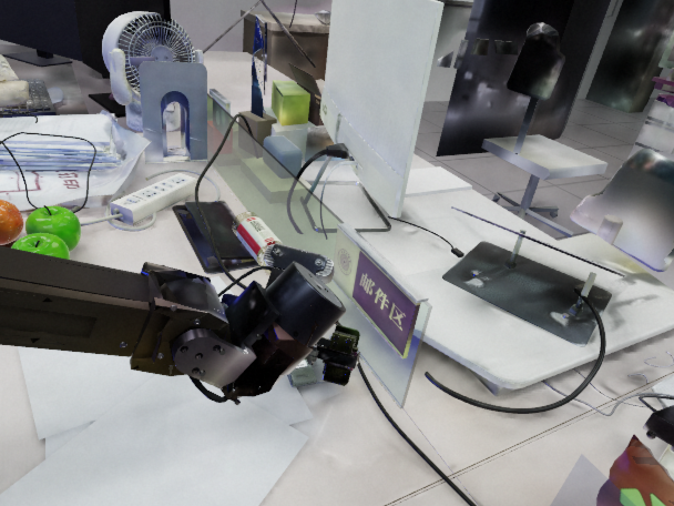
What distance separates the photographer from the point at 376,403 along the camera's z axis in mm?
631

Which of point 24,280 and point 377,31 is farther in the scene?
point 377,31

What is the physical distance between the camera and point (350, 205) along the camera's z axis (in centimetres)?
113.0

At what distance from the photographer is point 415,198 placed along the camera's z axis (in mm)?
1214

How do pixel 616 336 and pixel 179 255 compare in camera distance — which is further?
pixel 179 255

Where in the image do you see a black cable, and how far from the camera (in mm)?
[458,489], 533 mm

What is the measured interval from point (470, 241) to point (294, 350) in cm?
74.0

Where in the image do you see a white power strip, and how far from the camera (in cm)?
[166, 192], 99.2 cm

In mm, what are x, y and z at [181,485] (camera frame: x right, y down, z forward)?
(-160, 238, 496)

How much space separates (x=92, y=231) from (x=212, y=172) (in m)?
0.367

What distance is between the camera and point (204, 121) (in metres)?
1.202

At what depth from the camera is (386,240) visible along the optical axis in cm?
101.0

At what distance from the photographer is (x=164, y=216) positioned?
38.46 inches

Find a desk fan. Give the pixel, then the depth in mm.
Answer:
(115,51), 1208 mm

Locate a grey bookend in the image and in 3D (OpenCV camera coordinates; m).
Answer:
[156,84], at (-0.409, -0.381, 1.110)

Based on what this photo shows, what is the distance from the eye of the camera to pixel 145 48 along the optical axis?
1.251 metres

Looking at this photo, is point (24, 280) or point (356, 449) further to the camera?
point (356, 449)

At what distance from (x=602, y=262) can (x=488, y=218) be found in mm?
283

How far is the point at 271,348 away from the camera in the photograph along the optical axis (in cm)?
40.0

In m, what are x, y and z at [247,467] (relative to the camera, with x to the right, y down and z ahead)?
(-0.096, 0.231, 0.524)

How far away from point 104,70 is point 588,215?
1559 millimetres
